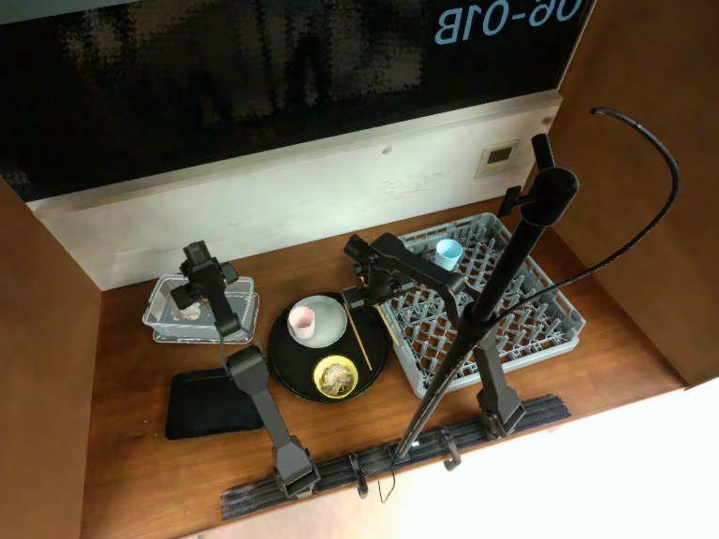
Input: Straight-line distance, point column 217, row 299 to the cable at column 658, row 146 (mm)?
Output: 741 mm
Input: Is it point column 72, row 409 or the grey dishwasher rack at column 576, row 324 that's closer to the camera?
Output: point column 72, row 409
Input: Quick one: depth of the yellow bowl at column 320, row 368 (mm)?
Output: 1095 mm
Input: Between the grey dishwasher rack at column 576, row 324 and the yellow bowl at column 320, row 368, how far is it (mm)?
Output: 722 mm
